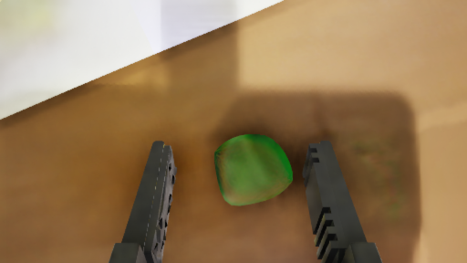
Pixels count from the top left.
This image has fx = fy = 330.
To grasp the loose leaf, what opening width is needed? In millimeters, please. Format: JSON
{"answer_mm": 28}
